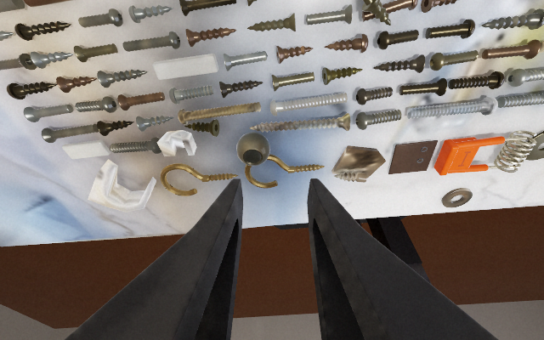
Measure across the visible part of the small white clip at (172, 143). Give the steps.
Physical size: about 1.8 cm
Opposite edges: (158, 144), (194, 142)
Size in pixels = sqrt((194 - 158)^2 + (144 - 142)^2) = 36 px
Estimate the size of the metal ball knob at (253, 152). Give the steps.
Physical size: about 1.7 cm
Opposite edges: (253, 131), (253, 165)
Size in pixels = 165 - 131 = 34 px
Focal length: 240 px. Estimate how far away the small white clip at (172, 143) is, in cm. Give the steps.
Distance = focal length * physical size / size in pixels = 240 * 1.8 / 36 = 12.0 cm
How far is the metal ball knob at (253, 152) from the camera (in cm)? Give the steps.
Distance = focal length * physical size / size in pixels = 240 * 1.7 / 34 = 12.0 cm
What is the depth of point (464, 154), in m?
0.131
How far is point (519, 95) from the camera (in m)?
0.114
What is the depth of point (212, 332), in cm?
7.2
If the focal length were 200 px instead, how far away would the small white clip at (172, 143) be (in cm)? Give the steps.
Distance = focal length * physical size / size in pixels = 200 * 1.8 / 36 = 10.0 cm
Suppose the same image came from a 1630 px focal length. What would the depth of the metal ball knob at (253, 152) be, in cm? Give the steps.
Distance = focal length * physical size / size in pixels = 1630 * 1.7 / 34 = 81.5 cm
